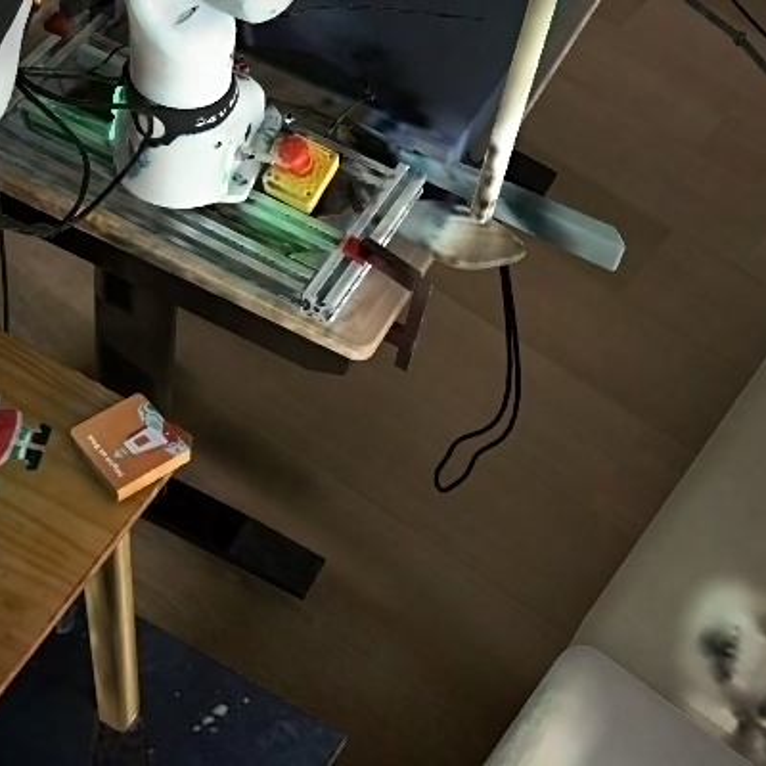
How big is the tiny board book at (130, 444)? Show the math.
True size ~ 7.3 cm
Opposite edges: (90, 468), (166, 423)
Size in pixels = sqrt((166 - 90)**2 + (468 - 423)**2) = 88 px
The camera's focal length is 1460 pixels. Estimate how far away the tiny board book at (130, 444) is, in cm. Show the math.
Depth = focal length * true size / size in pixels = 1460 * 7.3 / 88 = 121.1 cm
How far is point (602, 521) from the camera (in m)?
2.39
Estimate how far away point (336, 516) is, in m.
2.30
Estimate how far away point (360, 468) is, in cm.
236.3
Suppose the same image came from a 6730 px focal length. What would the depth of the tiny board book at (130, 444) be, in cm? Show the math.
Depth = focal length * true size / size in pixels = 6730 * 7.3 / 88 = 558.3 cm
